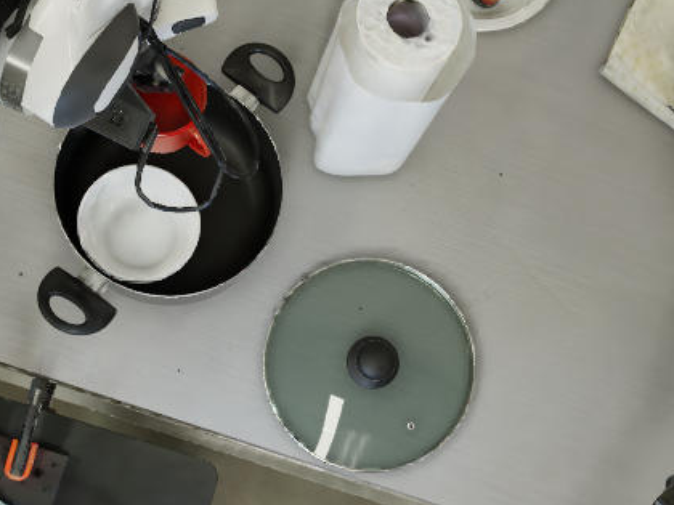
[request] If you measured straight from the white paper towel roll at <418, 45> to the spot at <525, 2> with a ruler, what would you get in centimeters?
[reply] 37 cm
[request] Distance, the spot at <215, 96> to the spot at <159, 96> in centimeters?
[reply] 8 cm
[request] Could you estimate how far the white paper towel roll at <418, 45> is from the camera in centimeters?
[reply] 120 cm
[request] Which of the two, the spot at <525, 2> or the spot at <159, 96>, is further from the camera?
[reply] the spot at <525, 2>
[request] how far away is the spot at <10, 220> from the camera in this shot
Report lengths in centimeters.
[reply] 139 cm
